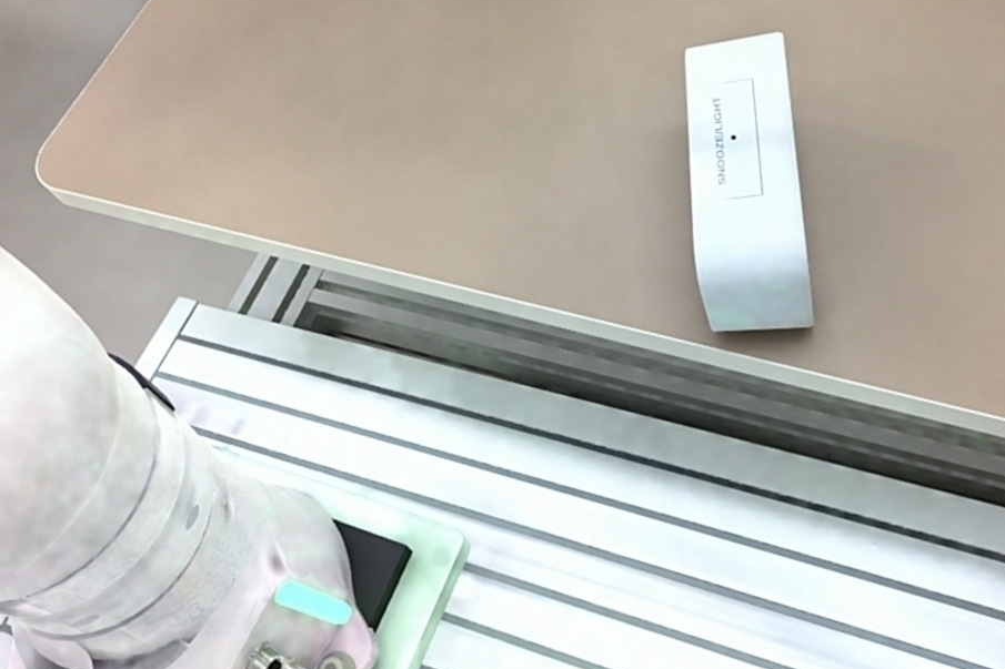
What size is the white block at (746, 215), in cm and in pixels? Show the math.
Actual span ≈ 13.8 cm
Edges: (728, 41), (758, 329)
Span in the image = √((758 − 728)² + (329 − 41)²) = 290 px
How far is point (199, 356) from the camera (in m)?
0.754
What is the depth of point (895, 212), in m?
0.531
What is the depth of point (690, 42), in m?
0.618
